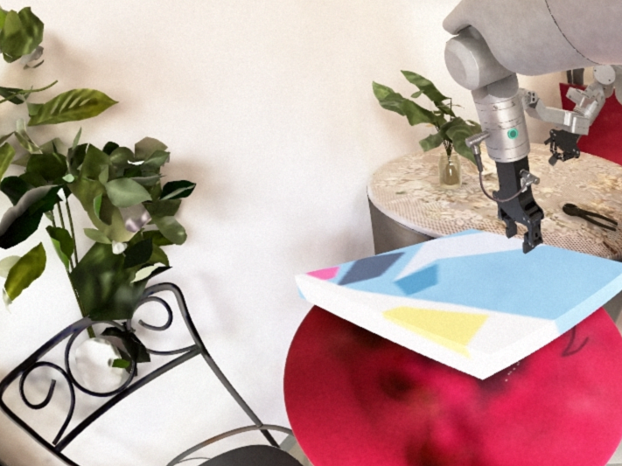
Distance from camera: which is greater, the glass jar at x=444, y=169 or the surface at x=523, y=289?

the glass jar at x=444, y=169

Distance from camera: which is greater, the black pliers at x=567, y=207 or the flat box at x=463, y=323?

the black pliers

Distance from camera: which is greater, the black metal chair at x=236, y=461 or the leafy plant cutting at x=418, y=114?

the leafy plant cutting

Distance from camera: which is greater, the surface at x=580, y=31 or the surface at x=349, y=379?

the surface at x=349, y=379

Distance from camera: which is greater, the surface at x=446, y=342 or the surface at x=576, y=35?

the surface at x=446, y=342

